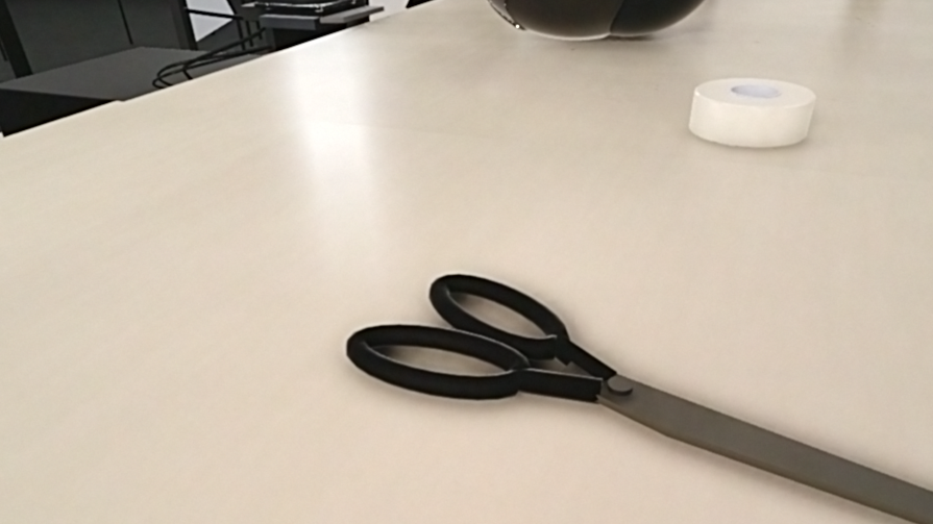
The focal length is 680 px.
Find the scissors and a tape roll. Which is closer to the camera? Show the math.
Scissors: at (619, 396), depth ≈ 21.1 cm
Tape roll: at (734, 100), depth ≈ 42.2 cm
Depths: 21.1 < 42.2
Answer: scissors
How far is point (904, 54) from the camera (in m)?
0.626
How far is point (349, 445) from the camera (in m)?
0.205
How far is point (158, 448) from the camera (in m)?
0.206
